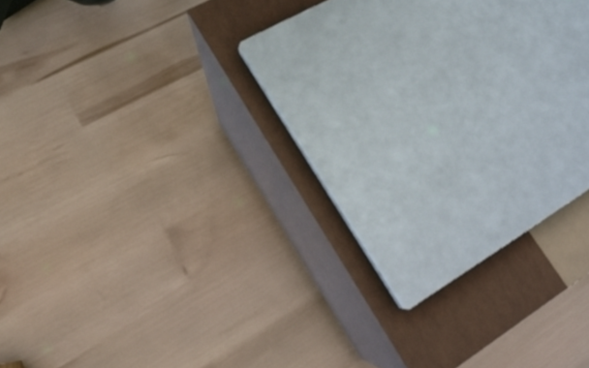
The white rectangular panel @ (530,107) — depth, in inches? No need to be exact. about 8 in
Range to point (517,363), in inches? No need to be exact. about 12 in
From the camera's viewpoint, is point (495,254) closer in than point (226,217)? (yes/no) yes
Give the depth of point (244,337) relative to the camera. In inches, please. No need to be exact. about 12 in
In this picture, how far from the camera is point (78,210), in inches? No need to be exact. about 12 in
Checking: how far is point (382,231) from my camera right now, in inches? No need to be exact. about 7 in
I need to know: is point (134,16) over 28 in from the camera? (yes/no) no
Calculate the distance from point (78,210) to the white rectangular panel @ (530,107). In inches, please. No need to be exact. about 11 in
